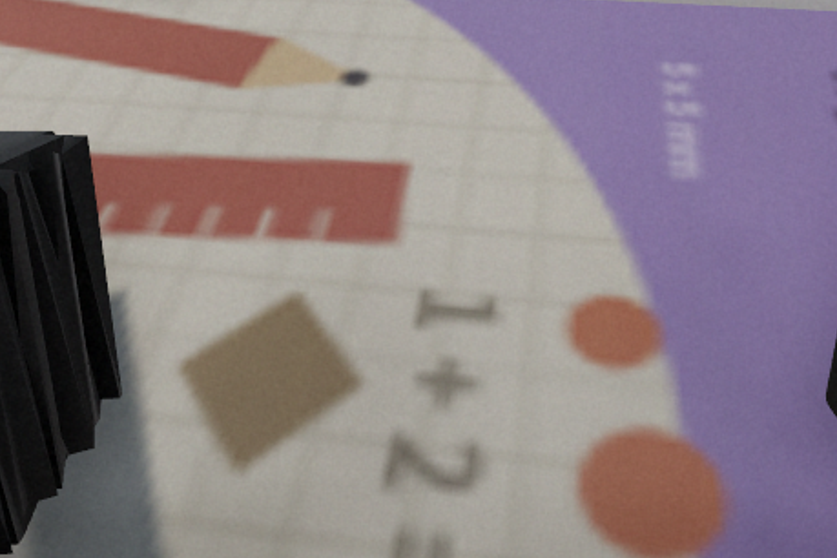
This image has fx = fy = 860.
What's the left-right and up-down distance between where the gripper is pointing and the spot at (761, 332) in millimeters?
right by 39 millimetres and down by 18 millimetres
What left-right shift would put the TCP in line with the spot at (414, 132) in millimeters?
left by 9 millimetres
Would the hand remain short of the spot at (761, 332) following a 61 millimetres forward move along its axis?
no
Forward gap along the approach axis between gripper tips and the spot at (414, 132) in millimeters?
approx. 63 millimetres
